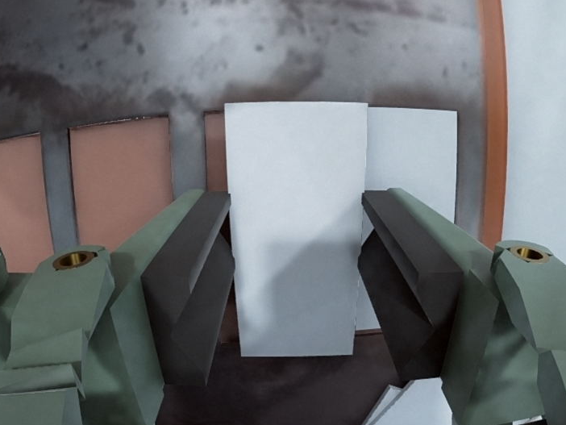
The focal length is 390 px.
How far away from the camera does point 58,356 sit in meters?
0.029

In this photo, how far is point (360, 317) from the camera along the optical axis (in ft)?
0.414

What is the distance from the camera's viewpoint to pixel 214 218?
0.079 metres

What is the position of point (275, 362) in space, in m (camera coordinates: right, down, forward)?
(-0.003, 0.052, 0.127)

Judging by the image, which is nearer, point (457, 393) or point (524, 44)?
point (457, 393)

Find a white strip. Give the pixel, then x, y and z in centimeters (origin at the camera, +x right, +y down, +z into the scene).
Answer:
(315,156), at (0.8, -1.4, 9.5)

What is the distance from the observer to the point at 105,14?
0.341 feet

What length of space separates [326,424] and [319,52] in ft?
0.436

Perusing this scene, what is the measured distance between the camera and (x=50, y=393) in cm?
2.3

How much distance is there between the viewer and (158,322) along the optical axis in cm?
5.6

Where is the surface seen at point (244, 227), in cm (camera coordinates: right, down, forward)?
(-1.0, 0.4, 10.1)

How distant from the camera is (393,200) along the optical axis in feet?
0.299

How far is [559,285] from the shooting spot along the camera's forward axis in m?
0.037

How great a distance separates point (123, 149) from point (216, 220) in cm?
5.6

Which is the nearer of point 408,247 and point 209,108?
point 408,247

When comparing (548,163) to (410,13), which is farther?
(548,163)

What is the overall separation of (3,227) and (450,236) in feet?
0.463

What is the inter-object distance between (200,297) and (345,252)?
0.045 meters
